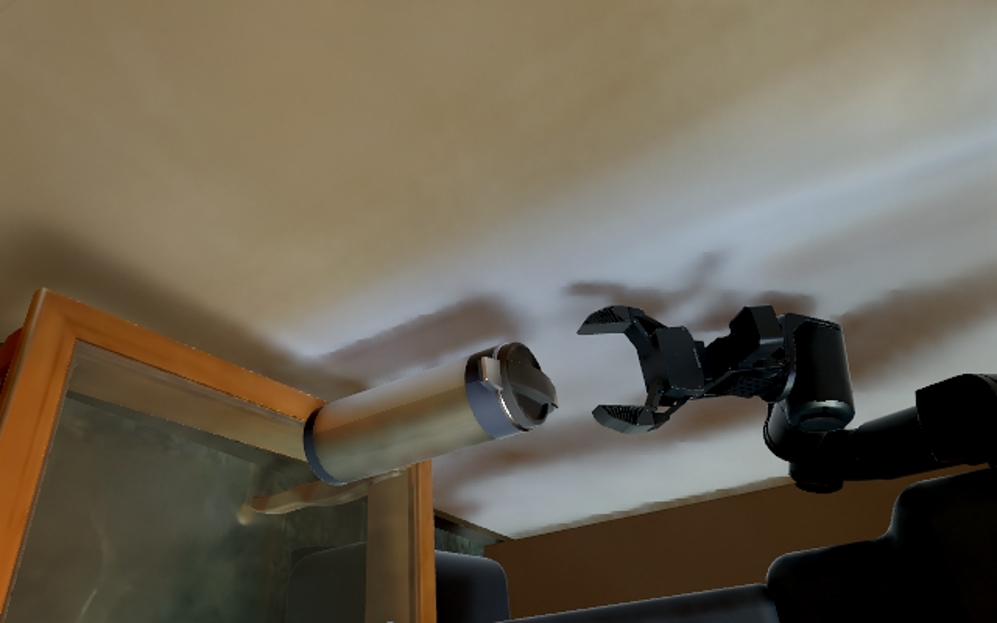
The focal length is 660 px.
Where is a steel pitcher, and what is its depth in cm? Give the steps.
Position in the image: (374, 418)
Edges: (400, 378), (424, 460)
Span in the image = sqrt((424 - 400)**2 + (460 - 378)**2) = 85 px
Physical span ~ 10.2 cm
Distance = focal length * physical span / span in the image = 660 * 10.2 / 85 = 79.2 cm
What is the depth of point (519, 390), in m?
0.723
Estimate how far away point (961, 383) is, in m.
0.742
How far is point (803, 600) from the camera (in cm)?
75.3
